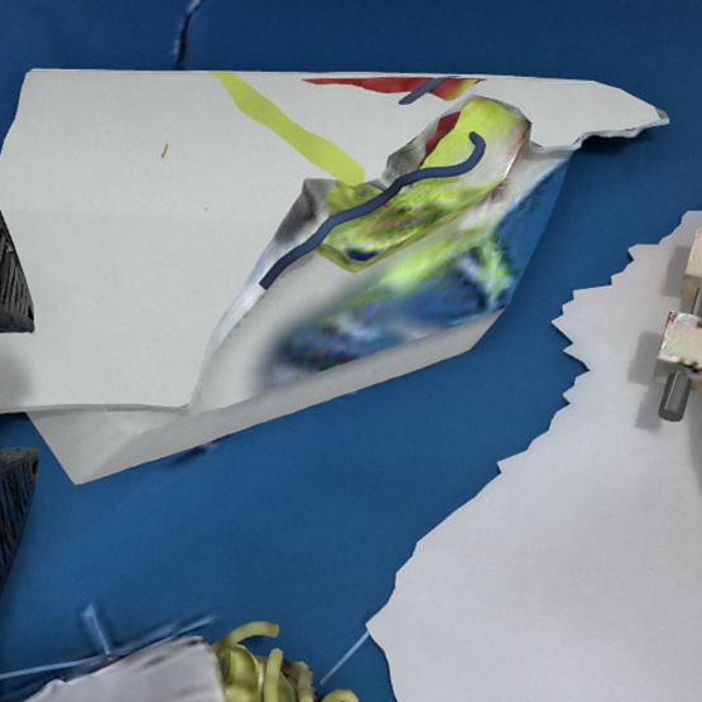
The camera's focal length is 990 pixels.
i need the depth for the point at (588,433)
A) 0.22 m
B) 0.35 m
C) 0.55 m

A

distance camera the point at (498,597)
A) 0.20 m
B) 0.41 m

A

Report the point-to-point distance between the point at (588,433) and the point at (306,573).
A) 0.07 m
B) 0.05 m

A

